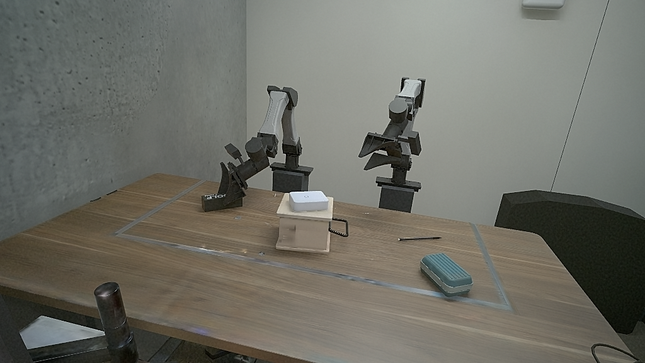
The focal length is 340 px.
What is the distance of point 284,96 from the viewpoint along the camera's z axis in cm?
126.6

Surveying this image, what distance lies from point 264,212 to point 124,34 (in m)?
0.780

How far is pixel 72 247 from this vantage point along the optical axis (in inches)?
34.57

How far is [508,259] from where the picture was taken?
99.3 centimetres

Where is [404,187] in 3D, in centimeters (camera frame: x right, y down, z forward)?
(36.1, 2.6, 150.4)

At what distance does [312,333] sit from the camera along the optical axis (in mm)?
669

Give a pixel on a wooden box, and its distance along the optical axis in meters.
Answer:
(310, 238), 0.934 meters

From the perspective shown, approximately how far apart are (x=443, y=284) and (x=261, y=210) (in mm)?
634

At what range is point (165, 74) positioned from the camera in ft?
4.607

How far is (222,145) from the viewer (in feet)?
6.446

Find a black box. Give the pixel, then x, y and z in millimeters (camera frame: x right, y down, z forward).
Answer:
[208, 205], at (-377, 78, 1121)

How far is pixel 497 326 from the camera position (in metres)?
0.728

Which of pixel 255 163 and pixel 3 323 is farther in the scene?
pixel 255 163

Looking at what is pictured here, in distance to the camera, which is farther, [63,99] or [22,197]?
[63,99]

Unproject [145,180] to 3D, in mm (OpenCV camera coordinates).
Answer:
(-701, -4, 1344)

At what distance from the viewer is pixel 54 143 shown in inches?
38.83

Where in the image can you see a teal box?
[442,267]

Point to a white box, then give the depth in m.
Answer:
(298,199), 0.934 m

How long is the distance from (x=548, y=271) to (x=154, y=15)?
1.589m

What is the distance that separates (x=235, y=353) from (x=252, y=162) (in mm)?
1035
